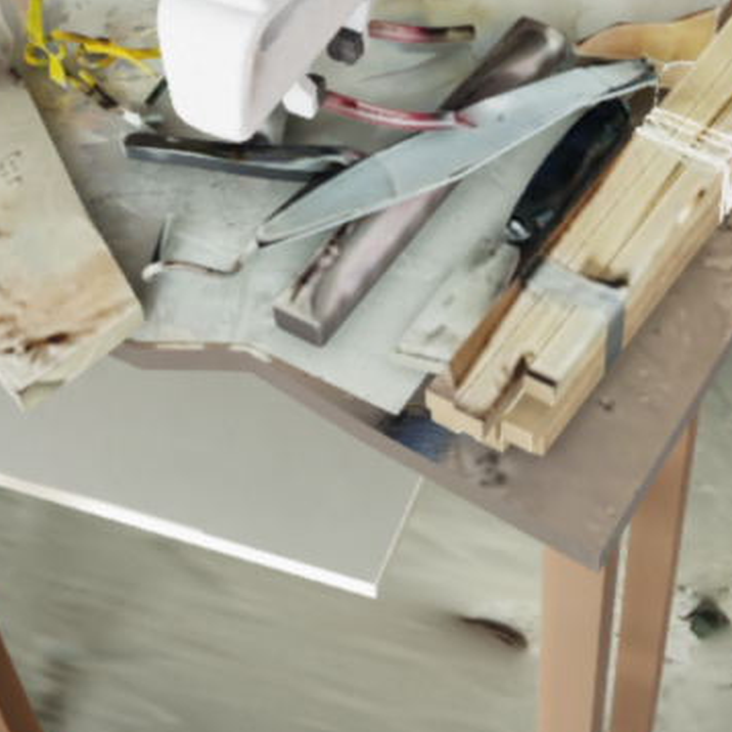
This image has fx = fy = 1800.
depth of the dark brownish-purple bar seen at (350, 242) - 0.87 meters
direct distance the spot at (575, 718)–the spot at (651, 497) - 0.26 meters
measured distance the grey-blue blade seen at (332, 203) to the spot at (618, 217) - 0.14 meters
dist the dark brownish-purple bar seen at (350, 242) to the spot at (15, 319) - 0.17 meters
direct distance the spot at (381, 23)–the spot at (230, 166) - 0.12 meters
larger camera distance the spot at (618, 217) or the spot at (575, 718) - The spot at (575, 718)
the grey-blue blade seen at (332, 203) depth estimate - 0.89 meters
